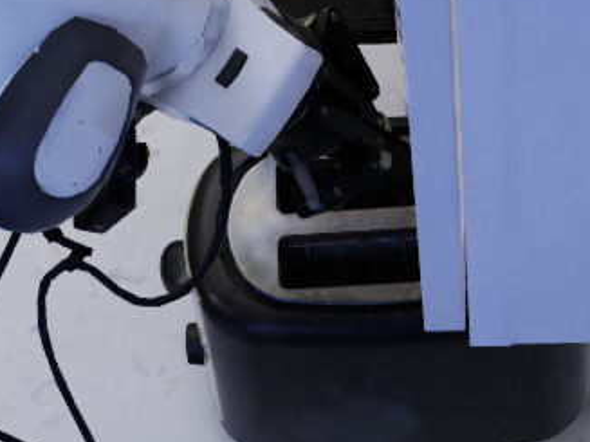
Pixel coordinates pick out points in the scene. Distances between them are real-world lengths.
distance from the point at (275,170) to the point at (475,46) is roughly 0.61 metres
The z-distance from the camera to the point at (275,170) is 1.61 metres.
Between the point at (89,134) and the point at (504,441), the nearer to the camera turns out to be the point at (89,134).
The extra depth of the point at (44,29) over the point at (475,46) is 0.28 metres.
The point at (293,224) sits 1.59 metres from the camera.
